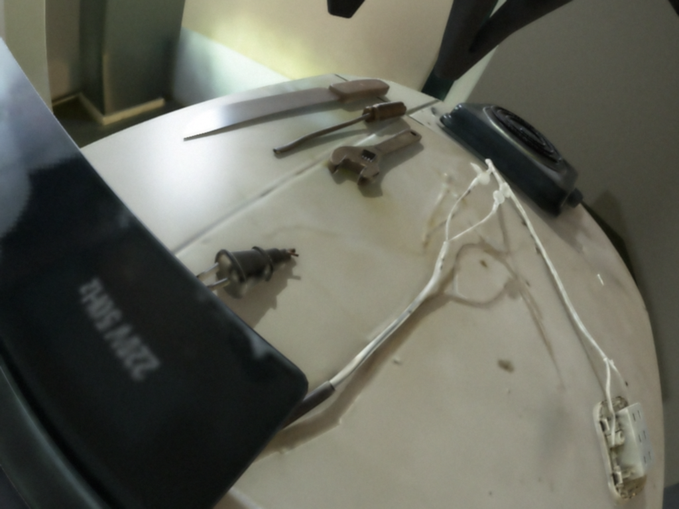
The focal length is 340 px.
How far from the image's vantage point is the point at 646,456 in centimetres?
15.9

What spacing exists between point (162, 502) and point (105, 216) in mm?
115

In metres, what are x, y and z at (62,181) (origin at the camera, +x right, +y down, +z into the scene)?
(-0.135, -0.036, 0.123)

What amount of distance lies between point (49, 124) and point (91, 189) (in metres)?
0.078

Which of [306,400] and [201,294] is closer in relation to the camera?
[201,294]

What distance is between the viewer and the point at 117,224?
0.122m

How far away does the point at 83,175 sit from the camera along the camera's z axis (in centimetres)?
13.0

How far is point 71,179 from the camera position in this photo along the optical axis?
125mm

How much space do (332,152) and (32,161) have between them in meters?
0.233

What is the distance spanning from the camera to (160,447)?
80 mm

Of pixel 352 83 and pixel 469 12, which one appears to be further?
pixel 352 83

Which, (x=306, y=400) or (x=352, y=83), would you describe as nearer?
(x=306, y=400)

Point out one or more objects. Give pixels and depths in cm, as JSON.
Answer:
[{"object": "black electric coil hot plate", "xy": [525, 169], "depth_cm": 39.4}, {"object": "cream socket block", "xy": [630, 449], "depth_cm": 16.8}, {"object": "knife", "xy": [195, 126], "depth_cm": 26.5}, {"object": "adjustable wrench", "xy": [338, 158], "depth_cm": 28.6}, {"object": "white cord", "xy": [323, 394], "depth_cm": 15.1}, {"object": "long screwdriver", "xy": [380, 110], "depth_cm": 37.5}]

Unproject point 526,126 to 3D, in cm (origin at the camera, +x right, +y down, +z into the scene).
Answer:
(31.8, -21.7, 48.2)

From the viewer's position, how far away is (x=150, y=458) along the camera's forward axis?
0.251 ft

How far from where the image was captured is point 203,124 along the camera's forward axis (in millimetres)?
269

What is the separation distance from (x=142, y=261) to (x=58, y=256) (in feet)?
0.127

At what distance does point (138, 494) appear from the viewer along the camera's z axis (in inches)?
2.68
